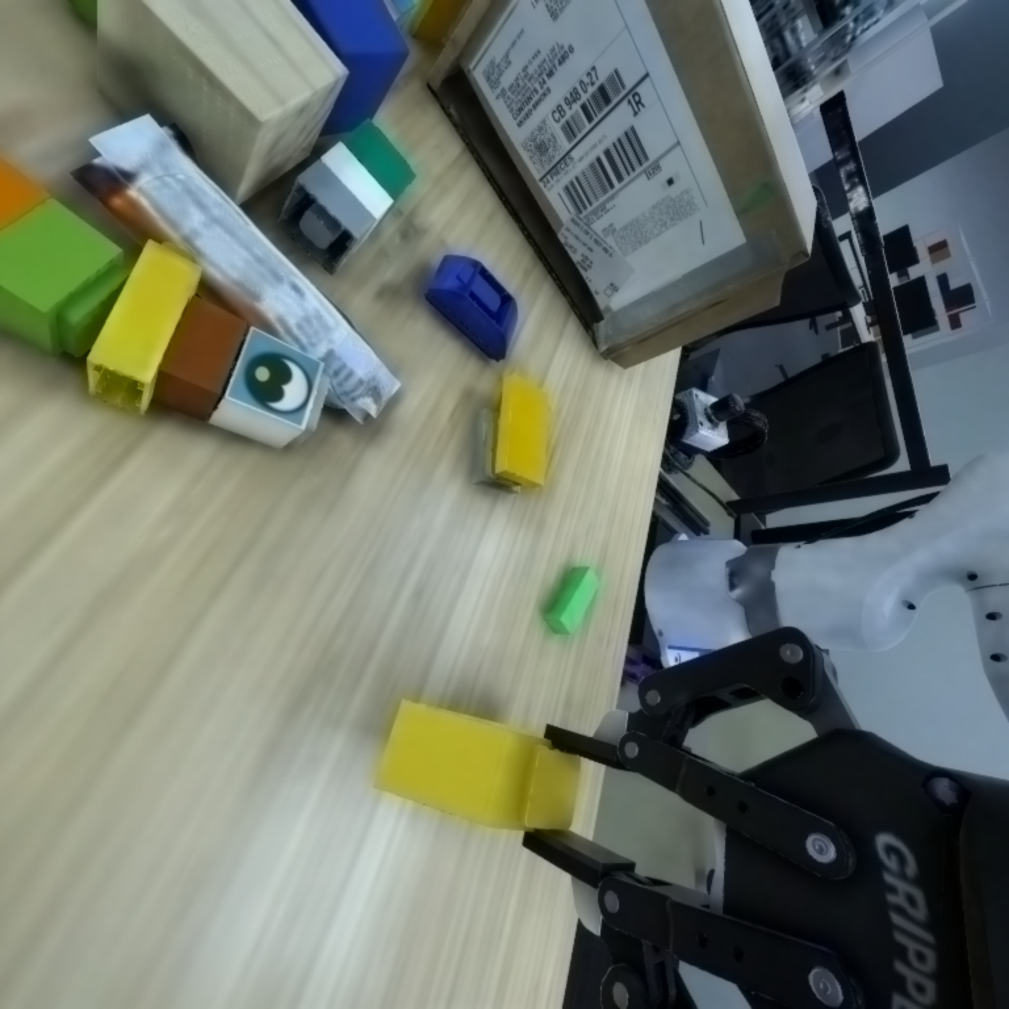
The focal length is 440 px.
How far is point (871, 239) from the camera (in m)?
0.695
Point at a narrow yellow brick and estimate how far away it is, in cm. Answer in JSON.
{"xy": [117, 380], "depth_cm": 16.0}
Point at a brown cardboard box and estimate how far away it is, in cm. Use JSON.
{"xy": [664, 233], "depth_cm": 30.2}
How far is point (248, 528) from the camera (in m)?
0.182
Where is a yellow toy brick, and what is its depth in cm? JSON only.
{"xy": [515, 431], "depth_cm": 25.8}
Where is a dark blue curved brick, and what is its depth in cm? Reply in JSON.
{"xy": [485, 301], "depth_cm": 26.4}
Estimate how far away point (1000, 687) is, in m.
0.346
